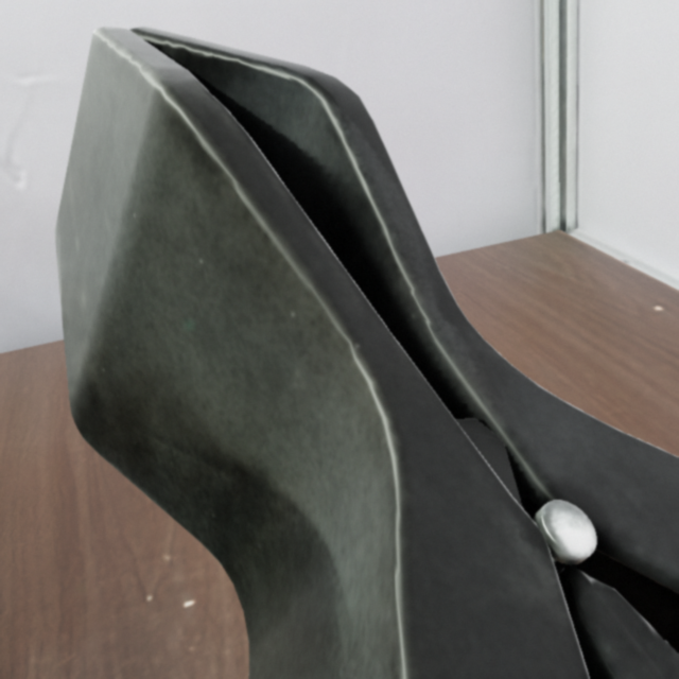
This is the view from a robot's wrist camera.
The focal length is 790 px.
Which is nearer in depth, point (677, 398) or point (11, 129)? Answer in a sentence. In this photo, of point (677, 398) and point (11, 129), the one closer to the camera is point (677, 398).
Which lies at the greater depth: point (44, 73) or point (555, 477)? Answer in a sentence. Of point (44, 73) and point (555, 477), the more remote from the camera is point (44, 73).
When you look at this photo, can you tell me which of the two, point (627, 312) or point (207, 633), is positioned farther away from the camera that took it? Answer in a sentence. Of the pair point (627, 312) and point (207, 633), the one farther out is point (627, 312).
Estimate how far from the lens point (632, 328) is. In centimeters, please. Answer in a sentence. In camera coordinates, point (632, 328) has a depth of 58.1 cm.
In three-dimensional space, how far apart are point (44, 73) and point (677, 398) (centimeters)? Answer in a sentence. Point (44, 73) and point (677, 398) are 55.8 cm apart.
Distance, point (11, 129) to point (632, 328) (centimeters)? Tell me briefly. Straight-line distance, point (11, 129) to point (632, 328): 53.5 cm.
